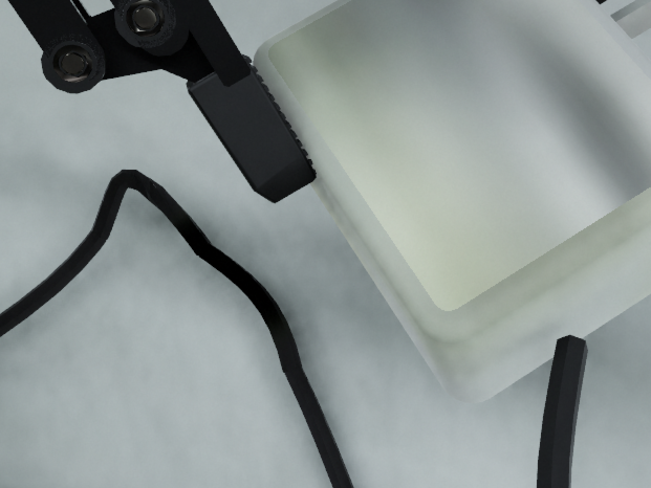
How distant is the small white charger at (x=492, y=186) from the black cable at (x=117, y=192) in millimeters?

128

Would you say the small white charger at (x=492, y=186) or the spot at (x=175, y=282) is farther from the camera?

spot at (x=175, y=282)

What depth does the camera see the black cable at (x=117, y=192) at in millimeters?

238

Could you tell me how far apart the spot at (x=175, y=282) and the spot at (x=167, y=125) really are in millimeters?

43

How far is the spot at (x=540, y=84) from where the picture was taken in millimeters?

133

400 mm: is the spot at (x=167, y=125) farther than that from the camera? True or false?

False.

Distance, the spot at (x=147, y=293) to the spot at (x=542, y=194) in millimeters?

146

